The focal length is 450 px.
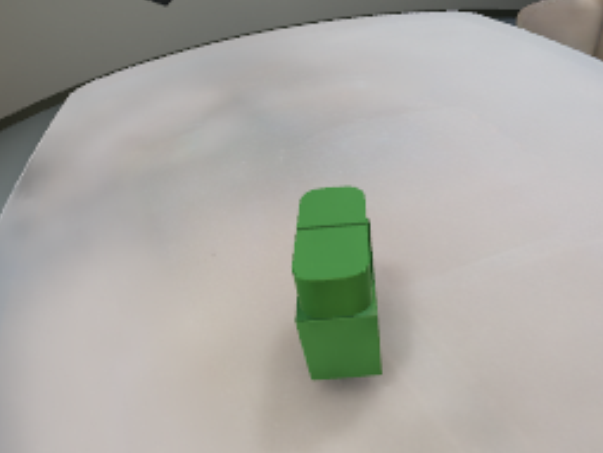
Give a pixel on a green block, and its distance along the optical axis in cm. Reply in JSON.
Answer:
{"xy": [343, 352], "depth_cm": 17.3}

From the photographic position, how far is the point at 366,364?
0.581ft

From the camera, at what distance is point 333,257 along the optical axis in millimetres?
161

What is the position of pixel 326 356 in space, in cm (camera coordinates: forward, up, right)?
(17.5, -5.2, 0.9)

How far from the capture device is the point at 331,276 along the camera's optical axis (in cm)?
15.3

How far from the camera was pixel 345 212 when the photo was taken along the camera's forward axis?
0.182m

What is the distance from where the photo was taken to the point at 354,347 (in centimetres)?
17.1

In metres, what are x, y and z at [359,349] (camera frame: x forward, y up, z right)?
(0.172, -0.048, 0.022)

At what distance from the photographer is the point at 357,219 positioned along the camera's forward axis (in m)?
0.177

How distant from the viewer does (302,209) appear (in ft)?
0.618

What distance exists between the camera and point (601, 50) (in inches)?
30.09

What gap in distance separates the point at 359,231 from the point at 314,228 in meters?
0.018
